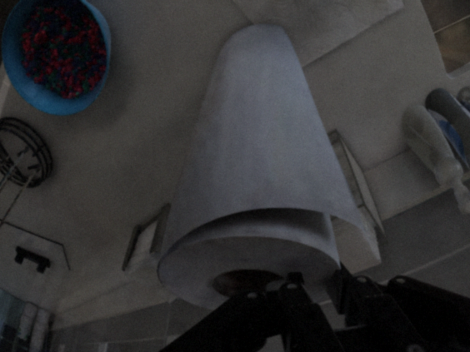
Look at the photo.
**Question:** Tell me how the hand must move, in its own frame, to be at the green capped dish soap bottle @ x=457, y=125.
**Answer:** 234 millimeters to the right; 118 millimeters up; 137 millimeters forward

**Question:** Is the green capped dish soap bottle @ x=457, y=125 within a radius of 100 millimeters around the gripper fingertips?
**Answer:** no

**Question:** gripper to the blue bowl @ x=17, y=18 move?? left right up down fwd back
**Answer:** 330 millimeters to the left; 261 millimeters up; 85 millimeters forward

